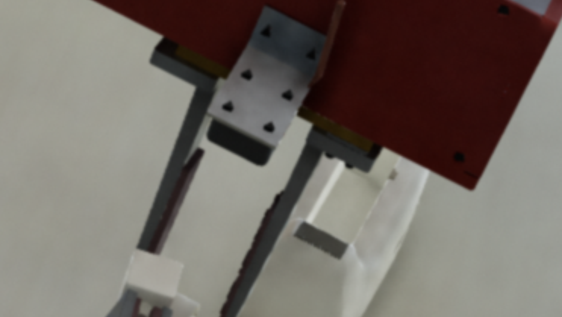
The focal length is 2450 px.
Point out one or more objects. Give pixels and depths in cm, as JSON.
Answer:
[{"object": "small white block", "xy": [140, 273], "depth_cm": 82.6}]

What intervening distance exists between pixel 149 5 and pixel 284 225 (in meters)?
0.100

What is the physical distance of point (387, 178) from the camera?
1.062 m

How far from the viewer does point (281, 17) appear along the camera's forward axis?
859 mm

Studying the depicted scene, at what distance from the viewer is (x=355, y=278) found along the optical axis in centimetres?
98.4

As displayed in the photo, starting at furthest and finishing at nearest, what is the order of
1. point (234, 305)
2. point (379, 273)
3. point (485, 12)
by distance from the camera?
1. point (379, 273)
2. point (234, 305)
3. point (485, 12)

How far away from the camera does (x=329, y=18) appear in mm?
856

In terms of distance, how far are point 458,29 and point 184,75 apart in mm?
106

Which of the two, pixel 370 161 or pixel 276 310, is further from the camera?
pixel 276 310

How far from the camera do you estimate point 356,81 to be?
2.833 feet

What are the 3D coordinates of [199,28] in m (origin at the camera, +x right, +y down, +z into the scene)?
(-0.029, -0.046, 0.872)

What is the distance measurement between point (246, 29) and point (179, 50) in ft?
0.098

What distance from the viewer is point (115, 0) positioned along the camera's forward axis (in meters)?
0.877

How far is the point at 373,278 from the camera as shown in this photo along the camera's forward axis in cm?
100.8

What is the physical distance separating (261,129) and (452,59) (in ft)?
0.232

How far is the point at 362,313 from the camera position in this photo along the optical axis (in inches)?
40.30

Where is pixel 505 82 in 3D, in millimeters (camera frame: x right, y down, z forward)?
(78, -26, 847)
